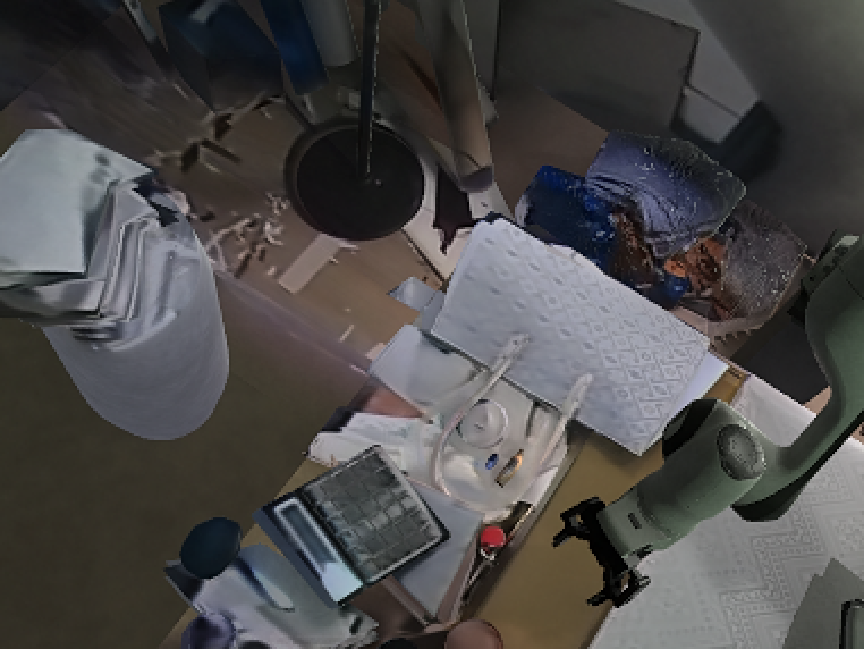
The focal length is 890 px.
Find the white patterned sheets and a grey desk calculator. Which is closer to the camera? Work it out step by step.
White patterned sheets: at (615, 348), depth ≈ 151.5 cm
Grey desk calculator: at (323, 534), depth ≈ 124.5 cm
Depths: 124.5 < 151.5
Answer: grey desk calculator
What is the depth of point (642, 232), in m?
2.445
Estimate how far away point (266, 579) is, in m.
1.234
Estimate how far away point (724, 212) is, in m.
2.526
